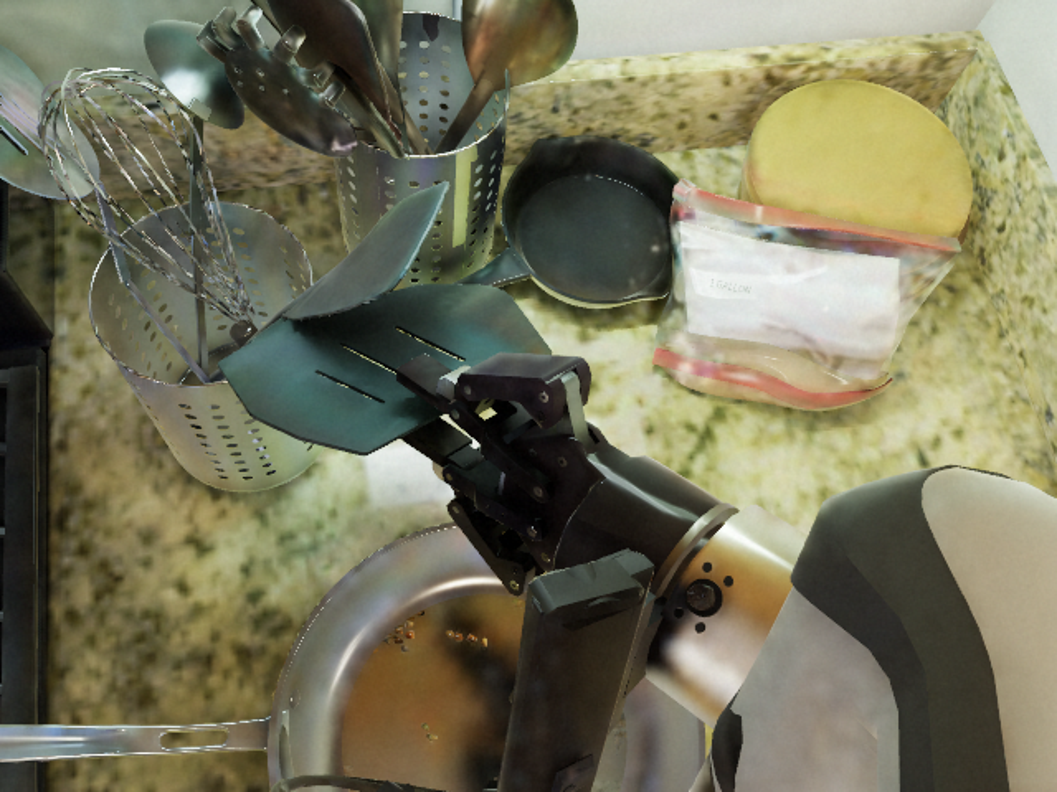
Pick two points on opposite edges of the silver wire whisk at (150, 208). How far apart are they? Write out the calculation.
Actual span ≈ 7.0 cm
Edge pixels: (115, 244), (206, 154)
Span in the image = √((206 − 115)² + (244 − 154)²) = 128 px
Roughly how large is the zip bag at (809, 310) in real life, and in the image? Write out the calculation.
Actual span ≈ 17.4 cm
Edge pixels: (672, 281), (904, 331)
Span in the image = √((904 − 672)² + (331 − 281)²) = 237 px
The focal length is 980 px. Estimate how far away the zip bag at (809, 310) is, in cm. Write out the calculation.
Distance from the camera = focal length × actual span / span in the image = 980 × 17.4 / 237 = 71.9 cm
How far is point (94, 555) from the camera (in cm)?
66.5
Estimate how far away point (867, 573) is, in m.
0.240
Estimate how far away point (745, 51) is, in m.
0.777
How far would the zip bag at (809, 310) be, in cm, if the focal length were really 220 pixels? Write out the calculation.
Distance from the camera = focal length × actual span / span in the image = 220 × 17.4 / 237 = 16.2 cm
